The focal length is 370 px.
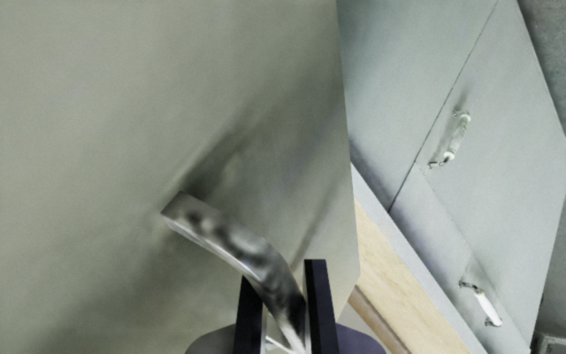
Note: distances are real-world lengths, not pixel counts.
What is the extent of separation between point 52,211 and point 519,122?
1013 mm

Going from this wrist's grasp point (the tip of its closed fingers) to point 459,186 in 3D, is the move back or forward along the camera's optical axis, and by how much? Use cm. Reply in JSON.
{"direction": "forward", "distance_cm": 55.4}

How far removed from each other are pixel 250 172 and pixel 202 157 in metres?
0.024

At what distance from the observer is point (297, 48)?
0.392 feet

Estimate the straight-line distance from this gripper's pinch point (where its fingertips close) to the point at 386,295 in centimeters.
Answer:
58.0

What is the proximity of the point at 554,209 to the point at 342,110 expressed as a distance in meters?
1.092

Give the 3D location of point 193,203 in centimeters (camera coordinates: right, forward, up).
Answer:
(-2.2, 9.1, -0.7)

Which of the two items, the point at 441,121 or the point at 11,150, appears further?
the point at 441,121

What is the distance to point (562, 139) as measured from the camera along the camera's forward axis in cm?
107.1

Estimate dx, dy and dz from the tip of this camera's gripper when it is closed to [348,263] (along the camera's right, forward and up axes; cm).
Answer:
(4.5, 13.5, -2.6)

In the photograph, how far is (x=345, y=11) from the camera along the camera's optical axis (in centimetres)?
50.4

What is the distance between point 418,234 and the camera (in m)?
0.586

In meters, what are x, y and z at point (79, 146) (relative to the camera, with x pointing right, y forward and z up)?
(-0.038, 0.068, 0.006)

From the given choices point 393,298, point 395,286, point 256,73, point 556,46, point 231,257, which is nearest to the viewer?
point 231,257

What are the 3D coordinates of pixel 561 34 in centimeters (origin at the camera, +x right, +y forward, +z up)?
(75.2, 100.0, 38.4)

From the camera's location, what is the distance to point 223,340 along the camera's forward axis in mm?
96

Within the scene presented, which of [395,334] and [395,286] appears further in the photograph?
[395,334]

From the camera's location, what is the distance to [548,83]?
3.643 feet

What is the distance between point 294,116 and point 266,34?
0.034 m

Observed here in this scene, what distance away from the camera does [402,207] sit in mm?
563

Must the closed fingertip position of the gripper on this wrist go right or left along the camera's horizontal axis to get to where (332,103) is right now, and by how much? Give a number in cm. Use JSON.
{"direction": "right", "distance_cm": 2.0}

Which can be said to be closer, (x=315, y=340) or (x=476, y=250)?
(x=315, y=340)

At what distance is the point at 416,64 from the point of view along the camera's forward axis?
60.8 cm

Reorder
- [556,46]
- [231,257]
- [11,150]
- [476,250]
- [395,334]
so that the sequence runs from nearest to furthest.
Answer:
[11,150]
[231,257]
[476,250]
[395,334]
[556,46]

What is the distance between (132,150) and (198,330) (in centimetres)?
7.1

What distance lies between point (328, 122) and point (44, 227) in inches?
4.50

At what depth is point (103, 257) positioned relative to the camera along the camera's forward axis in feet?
0.264
